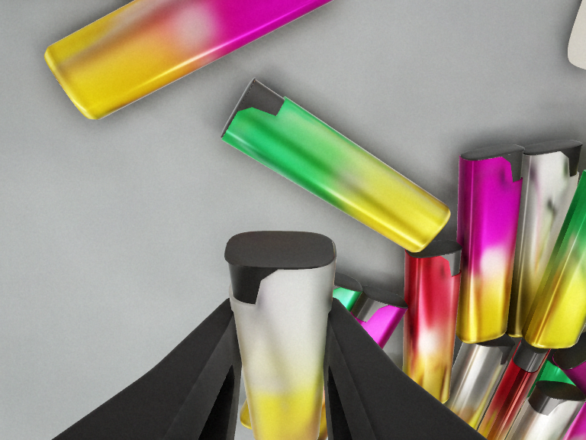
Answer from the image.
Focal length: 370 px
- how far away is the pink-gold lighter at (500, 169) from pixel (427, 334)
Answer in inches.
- 3 inches.
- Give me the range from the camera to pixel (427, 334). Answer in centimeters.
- 15 centimeters.
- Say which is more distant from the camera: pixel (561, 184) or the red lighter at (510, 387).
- The red lighter at (510, 387).
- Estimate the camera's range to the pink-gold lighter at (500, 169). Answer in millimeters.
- 121 millimeters.
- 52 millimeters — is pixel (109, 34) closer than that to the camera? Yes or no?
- No.
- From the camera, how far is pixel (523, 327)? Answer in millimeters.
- 148 millimeters.
